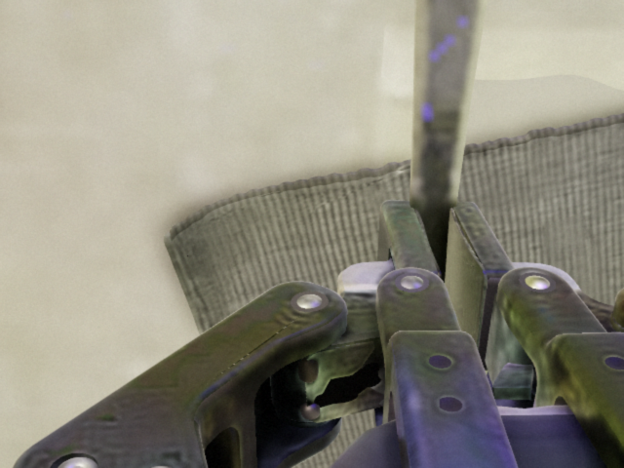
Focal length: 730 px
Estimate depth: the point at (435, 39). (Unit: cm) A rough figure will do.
It's 15cm away.
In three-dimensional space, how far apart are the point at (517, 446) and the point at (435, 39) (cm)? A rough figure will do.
9cm or so.
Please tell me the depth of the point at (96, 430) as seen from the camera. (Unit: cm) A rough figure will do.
It's 9cm away.
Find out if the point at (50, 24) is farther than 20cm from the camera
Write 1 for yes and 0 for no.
1
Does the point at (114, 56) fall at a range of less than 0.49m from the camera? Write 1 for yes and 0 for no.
1
